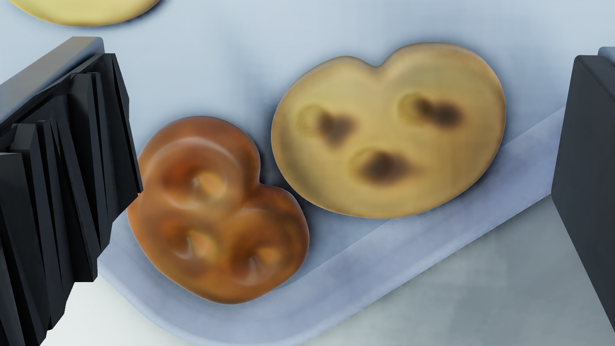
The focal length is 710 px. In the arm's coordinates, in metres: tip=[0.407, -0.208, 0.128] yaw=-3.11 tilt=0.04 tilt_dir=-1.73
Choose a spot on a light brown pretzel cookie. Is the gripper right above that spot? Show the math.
Light brown pretzel cookie: at (438, 134)
Spot straight below the gripper: (350, 10)
Error right in the image ≈ 0.019 m
Error up in the image ≈ -0.024 m
Image right, in the arm's axes = (cos(yaw), sin(yaw)) = (cos(-3.11), sin(-3.11)) = (-1.000, -0.032)
Image up, in the arm's axes = (-sin(yaw), cos(yaw)) = (0.032, -1.000)
Move = error right × image right + error up × image up = 0.019 × (-1.000, -0.032) + (-0.024) × (0.032, -1.000) = (-0.020, 0.023) m
Target = tip + move = (0.407, -0.208) + (-0.020, 0.023) = (0.387, -0.185) m
Distance to move = √((-0.020)² + 0.023²) = 0.030 m
Lined up (within 0.02 m)? 0.030 ≥ 0.02, so no
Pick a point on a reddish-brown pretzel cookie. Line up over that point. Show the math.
Reddish-brown pretzel cookie: at (204, 222)
Spot straight below the gripper: (350, 10)
Error right in the image ≈ -0.031 m
Error up in the image ≈ -0.046 m
Image right, in the arm's axes = (cos(yaw), sin(yaw)) = (cos(-3.11), sin(-3.11)) = (-1.000, -0.032)
Image up, in the arm's axes = (-sin(yaw), cos(yaw)) = (0.032, -1.000)
Move = error right × image right + error up × image up = -0.031 × (-1.000, -0.032) + (-0.046) × (0.032, -1.000) = (0.030, 0.047) m
Target = tip + move = (0.407, -0.208) + (0.030, 0.047) = (0.437, -0.161) m
Distance to move = √(0.030² + 0.047²) = 0.056 m
Lined up to begin with (within 0.02 m)? 0.056 ≥ 0.02, so no
